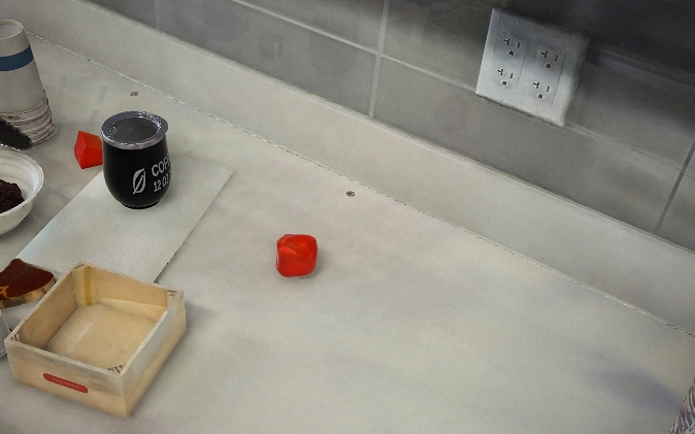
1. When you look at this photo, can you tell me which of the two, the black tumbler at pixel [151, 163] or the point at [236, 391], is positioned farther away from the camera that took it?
It would be the black tumbler at pixel [151, 163].
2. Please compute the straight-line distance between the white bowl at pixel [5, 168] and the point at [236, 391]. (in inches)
About 18.6 inches.
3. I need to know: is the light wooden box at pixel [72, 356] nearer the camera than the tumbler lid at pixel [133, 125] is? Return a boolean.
true
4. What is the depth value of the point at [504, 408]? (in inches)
33.5 inches.
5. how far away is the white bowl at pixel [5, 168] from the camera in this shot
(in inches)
Around 41.0 inches.
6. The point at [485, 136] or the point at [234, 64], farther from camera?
The point at [234, 64] sits farther back.
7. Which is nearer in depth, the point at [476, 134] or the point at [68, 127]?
The point at [476, 134], I think.
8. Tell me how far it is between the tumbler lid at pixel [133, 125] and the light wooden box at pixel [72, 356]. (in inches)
Approximately 12.6 inches.
